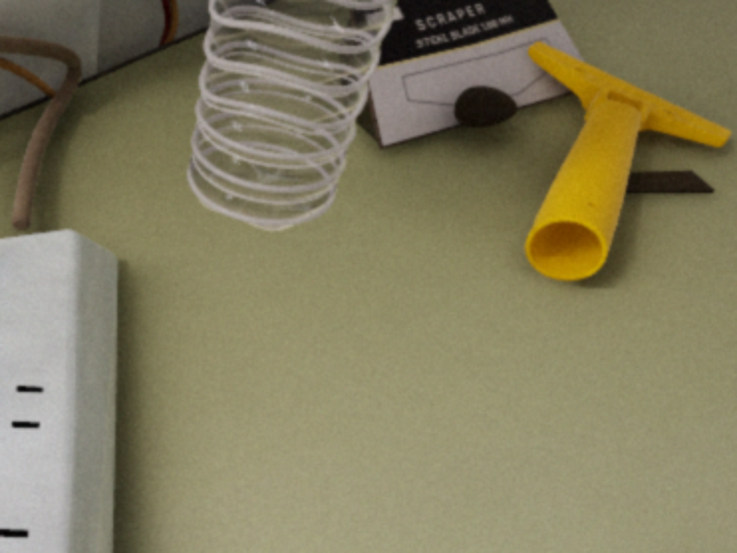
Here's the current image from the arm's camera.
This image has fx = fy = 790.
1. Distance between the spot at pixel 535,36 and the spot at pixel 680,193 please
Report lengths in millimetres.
approx. 131 mm
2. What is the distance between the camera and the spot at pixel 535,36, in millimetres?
approx. 515 mm
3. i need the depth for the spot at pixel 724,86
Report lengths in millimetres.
approx. 566 mm
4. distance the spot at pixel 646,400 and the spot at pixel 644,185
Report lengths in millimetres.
approx. 151 mm
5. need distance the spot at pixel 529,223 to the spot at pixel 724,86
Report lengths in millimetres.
approx. 234 mm
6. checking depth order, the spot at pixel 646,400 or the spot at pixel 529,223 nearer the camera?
the spot at pixel 646,400
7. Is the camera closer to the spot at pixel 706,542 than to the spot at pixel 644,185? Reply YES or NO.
YES
